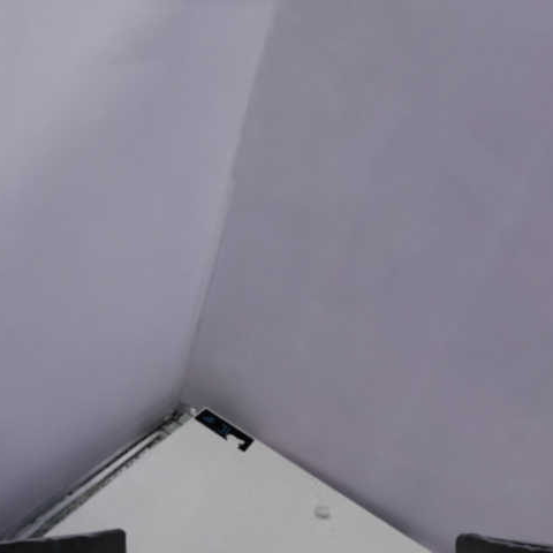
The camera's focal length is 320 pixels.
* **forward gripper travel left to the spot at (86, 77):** 23.6cm
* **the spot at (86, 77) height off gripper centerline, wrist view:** up: 21.5cm
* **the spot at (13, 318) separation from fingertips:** 36.3cm
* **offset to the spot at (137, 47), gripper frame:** left: 16.0cm / up: 26.0cm / forward: 27.1cm
